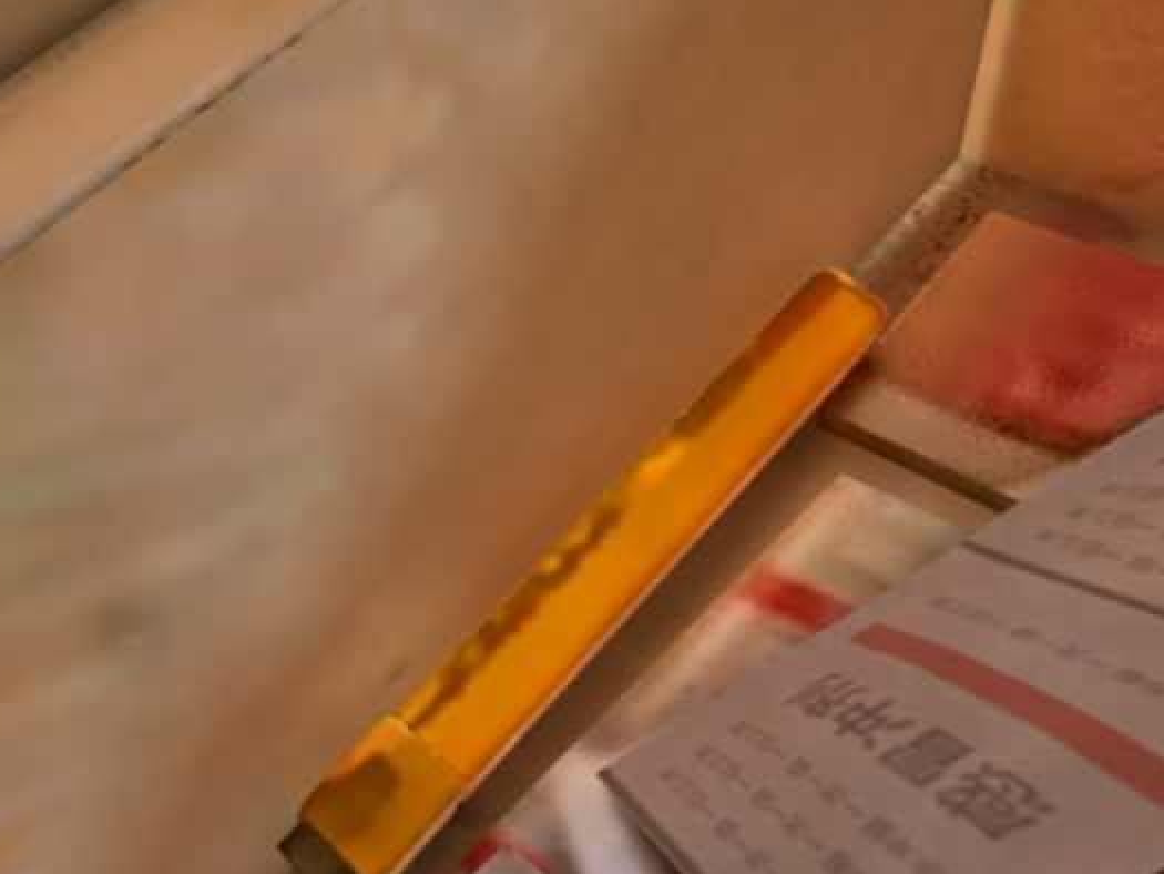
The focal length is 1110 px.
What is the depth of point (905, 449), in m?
0.18
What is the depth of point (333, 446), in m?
0.13
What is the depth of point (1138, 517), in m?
0.15
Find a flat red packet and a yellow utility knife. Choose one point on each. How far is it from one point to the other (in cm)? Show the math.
Flat red packet: at (985, 393), depth: about 18.6 cm
Yellow utility knife: at (701, 466), depth: about 16.9 cm
Offset across the image: about 5.3 cm
Depth offset = 18.6 - 16.9 = 1.7 cm
Straight-line distance = sqrt(offset across the image^2 + depth offset^2) = sqrt(5.3^2 + 1.7^2) = 5.6 cm
